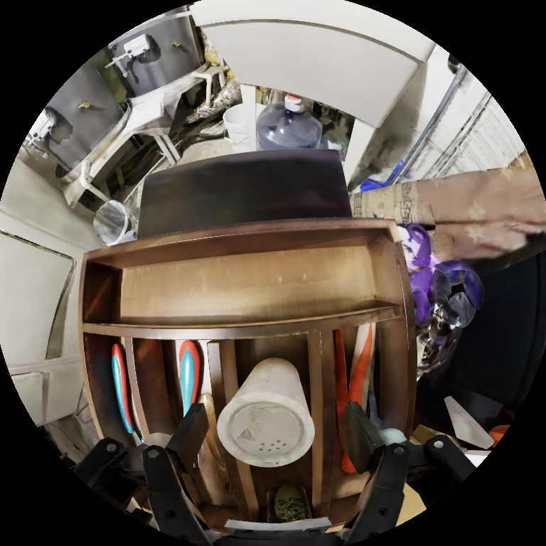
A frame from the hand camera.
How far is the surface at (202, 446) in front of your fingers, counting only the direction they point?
2.8 centimetres
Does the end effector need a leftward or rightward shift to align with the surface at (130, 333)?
left
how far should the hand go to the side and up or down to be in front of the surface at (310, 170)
right 3.7 centimetres / up 18.4 centimetres
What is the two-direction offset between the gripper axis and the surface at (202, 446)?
left 7.0 centimetres / down 8.9 centimetres
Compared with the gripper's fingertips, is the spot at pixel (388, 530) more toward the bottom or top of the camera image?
bottom
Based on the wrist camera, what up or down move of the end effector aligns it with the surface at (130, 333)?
up 3.4 centimetres
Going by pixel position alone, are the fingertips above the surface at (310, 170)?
no
